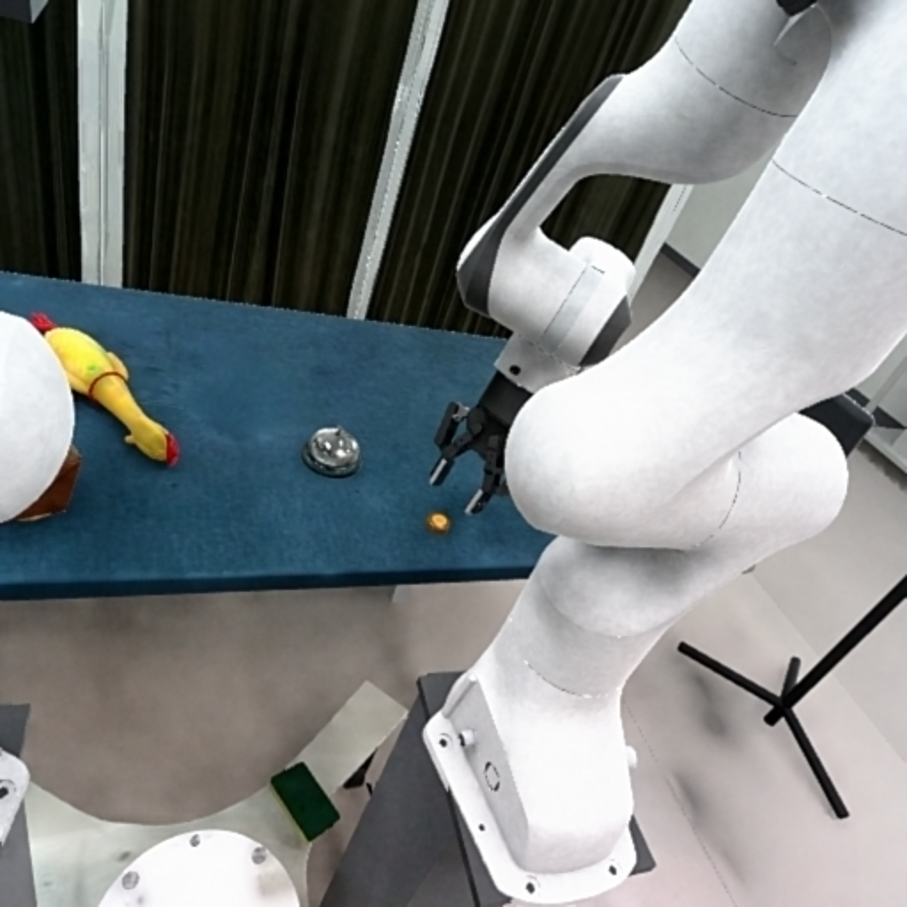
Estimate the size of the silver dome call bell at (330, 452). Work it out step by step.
Physical size ≈ 7.2 cm
Edges: (313, 435), (352, 474)
Size in the image = √((352 − 313)² + (474 − 435)²) = 55 px
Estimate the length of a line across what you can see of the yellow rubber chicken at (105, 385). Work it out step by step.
Physical size ≈ 5.7 cm
Edges: (91, 400), (123, 367)
Size in the image = √((123 − 91)² + (400 − 367)²) = 46 px
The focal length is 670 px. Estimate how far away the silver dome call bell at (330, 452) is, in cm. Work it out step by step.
Depth = focal length × physical size ÷ size in the image = 670 × 7.2 ÷ 55 = 87.7 cm
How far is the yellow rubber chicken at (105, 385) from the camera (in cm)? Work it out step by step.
Depth = focal length × physical size ÷ size in the image = 670 × 5.7 ÷ 46 = 83.0 cm
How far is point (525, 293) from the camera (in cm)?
64.6
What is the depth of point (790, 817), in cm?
154.2
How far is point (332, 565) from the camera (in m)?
0.753
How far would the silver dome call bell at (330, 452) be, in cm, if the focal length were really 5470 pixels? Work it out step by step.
Depth = focal length × physical size ÷ size in the image = 5470 × 7.2 ÷ 55 = 716.1 cm
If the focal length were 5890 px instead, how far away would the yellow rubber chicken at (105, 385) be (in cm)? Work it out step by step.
Depth = focal length × physical size ÷ size in the image = 5890 × 5.7 ÷ 46 = 729.8 cm
